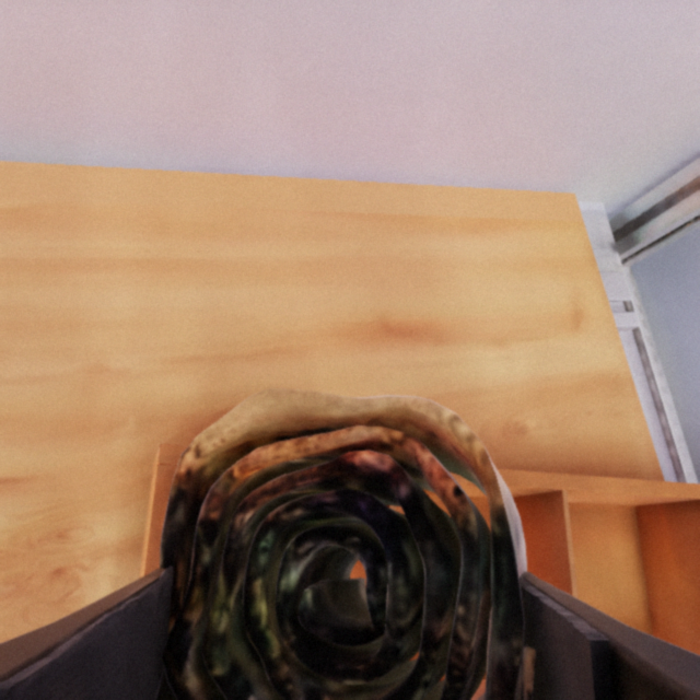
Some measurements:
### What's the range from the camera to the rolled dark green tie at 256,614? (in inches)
5.0 inches.

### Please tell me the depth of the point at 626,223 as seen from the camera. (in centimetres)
About 42.8 centimetres.

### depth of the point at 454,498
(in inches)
Somewhere near 4.6 inches.

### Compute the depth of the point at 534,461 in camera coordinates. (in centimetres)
Maybe 32.0 centimetres.

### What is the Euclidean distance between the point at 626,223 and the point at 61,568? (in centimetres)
They're about 40.8 centimetres apart.

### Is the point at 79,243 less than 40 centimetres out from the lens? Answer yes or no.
Yes

